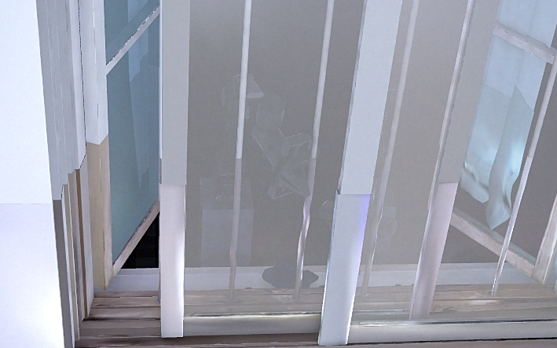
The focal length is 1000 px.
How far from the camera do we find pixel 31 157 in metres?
1.898

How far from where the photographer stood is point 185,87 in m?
1.902

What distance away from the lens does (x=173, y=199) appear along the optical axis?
6.799 ft

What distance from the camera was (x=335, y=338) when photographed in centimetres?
232.4

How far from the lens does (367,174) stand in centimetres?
203.3

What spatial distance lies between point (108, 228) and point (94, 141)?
0.888 feet

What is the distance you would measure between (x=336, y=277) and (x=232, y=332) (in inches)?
11.96

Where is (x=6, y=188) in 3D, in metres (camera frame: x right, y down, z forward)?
(-0.526, 0.027, 1.937)

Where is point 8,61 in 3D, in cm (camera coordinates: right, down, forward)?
(-47.8, -19.9, 176.4)

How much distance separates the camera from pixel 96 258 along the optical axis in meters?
2.341

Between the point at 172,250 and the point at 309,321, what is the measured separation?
0.394 metres

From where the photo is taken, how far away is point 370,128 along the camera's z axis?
196.1 cm

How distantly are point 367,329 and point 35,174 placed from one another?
2.819 ft

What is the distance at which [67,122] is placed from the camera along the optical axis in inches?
77.61

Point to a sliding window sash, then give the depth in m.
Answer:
[469,194], 2.108 m
